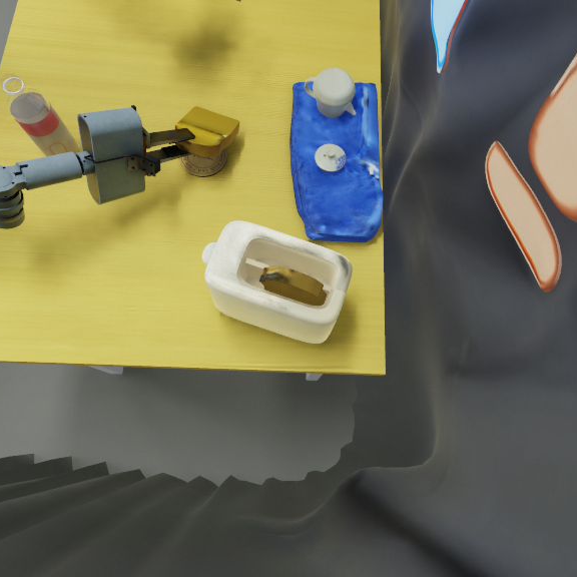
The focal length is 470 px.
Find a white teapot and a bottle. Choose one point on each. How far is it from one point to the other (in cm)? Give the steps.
White teapot: pixel (334, 95), depth ≈ 91.3 cm
Bottle: pixel (54, 129), depth ≈ 83.2 cm
Difference in the image plane ≈ 50.8 cm
Depth difference = 91.3 - 83.2 = 8.1 cm
Total distance = √(difference in the image plane² + depth difference²) = √(50.8² + 8.1²) = 51.4 cm
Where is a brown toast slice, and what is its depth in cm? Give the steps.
Pixel: (215, 129)
Opposite edges: (176, 123), (231, 142)
Size in pixels = √((231 - 176)² + (142 - 123)²) = 58 px
True size ≈ 10.5 cm
Depth = focal length · true size / size in pixels = 470 · 10.5 / 58 = 85.1 cm
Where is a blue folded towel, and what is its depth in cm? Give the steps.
Pixel: (335, 205)
Opposite edges: (290, 164), (379, 159)
Size in pixels = √((379 - 290)² + (164 - 159)²) = 89 px
True size ≈ 18.1 cm
Depth = focal length · true size / size in pixels = 470 · 18.1 / 89 = 95.6 cm
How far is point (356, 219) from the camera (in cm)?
89.9
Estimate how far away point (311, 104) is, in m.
0.983
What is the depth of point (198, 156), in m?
0.949
